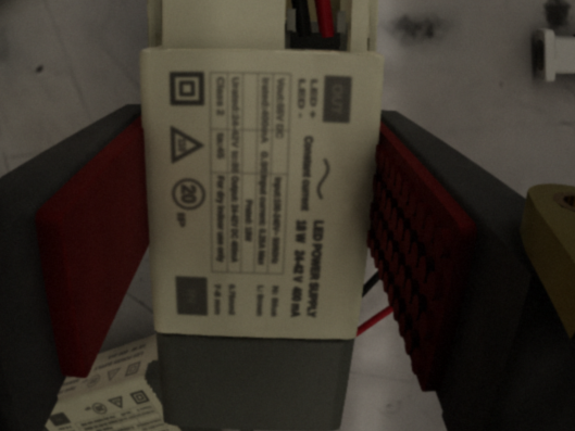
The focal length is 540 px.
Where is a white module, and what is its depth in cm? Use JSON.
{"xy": [213, 66], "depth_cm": 8.3}
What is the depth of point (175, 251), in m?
0.096
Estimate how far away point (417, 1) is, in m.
0.154
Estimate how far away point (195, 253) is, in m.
0.095
